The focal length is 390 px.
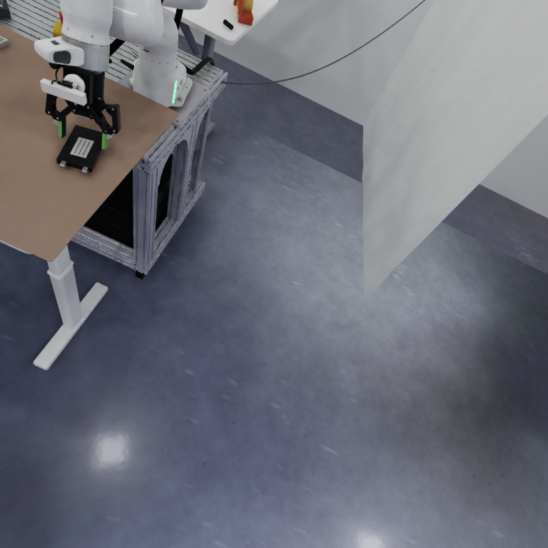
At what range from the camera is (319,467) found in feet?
5.06

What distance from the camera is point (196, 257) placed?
1.91 meters

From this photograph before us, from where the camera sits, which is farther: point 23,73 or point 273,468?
point 273,468

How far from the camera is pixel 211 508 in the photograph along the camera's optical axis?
135.4 centimetres

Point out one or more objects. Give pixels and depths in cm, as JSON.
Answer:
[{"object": "tape dispenser", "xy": [244, 8], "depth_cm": 160.0}]

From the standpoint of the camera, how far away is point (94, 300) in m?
1.59

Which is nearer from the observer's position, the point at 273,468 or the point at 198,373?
the point at 273,468

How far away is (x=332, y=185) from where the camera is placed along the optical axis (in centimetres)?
255.5

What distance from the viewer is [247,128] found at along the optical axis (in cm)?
261.2

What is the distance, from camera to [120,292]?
5.543ft

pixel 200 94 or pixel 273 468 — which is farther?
pixel 273 468

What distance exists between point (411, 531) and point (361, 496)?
0.759ft

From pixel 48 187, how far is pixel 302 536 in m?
1.39

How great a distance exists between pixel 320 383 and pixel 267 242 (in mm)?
800

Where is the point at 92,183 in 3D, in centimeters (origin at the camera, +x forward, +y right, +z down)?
(87.0, -40.9, -20.5)

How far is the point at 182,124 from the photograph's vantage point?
127.7cm

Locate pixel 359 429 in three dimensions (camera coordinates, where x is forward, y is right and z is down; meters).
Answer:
(1.682, 0.371, 0.676)

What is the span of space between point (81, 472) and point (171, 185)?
3.664ft
